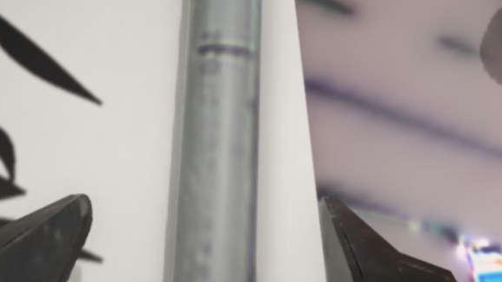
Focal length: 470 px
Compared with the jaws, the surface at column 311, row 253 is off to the right.
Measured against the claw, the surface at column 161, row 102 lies left.
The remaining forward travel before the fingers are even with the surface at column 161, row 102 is 5 cm.
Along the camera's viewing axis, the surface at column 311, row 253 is 13 cm out.
